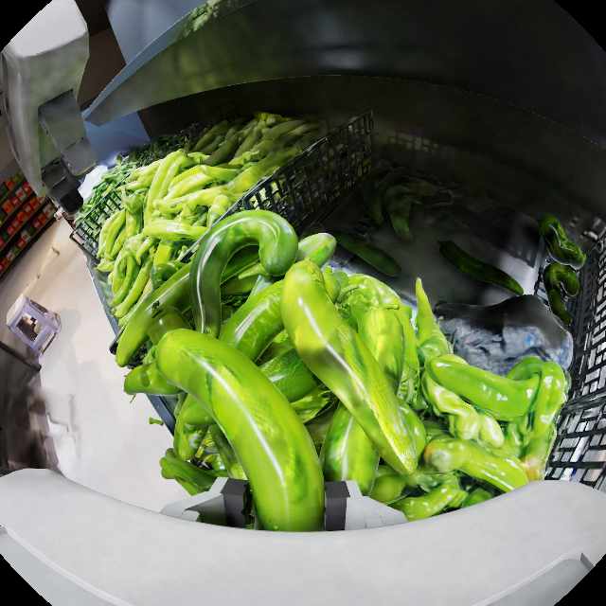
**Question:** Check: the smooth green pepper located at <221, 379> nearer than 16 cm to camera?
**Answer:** Yes.

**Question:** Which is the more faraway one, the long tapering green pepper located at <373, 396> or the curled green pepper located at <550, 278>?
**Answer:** curled green pepper

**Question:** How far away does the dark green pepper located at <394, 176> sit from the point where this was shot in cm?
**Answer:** 52.7

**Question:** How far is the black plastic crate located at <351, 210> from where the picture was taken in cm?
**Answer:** 56.5

